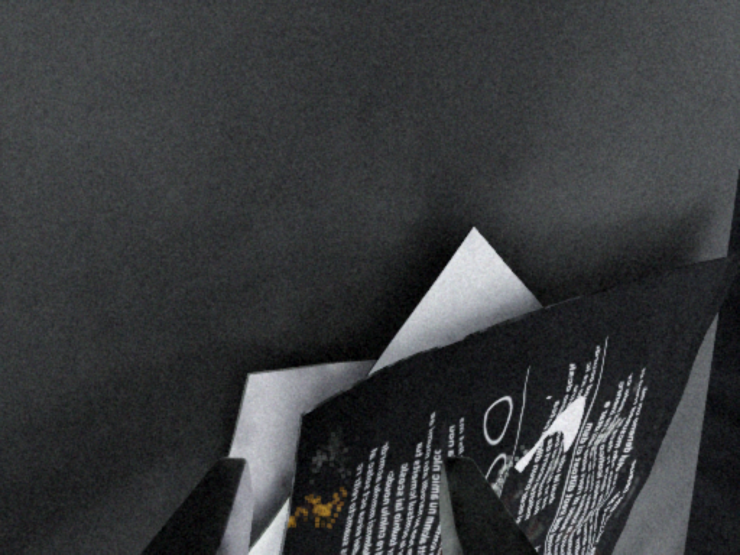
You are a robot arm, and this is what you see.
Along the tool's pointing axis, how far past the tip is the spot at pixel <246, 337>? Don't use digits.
Fifteen millimetres

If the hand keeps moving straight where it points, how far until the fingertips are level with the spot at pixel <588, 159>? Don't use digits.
Sixty-nine millimetres

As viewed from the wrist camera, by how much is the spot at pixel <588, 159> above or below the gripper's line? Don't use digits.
Up by twenty-four millimetres

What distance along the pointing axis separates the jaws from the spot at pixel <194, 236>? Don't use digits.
Twelve millimetres

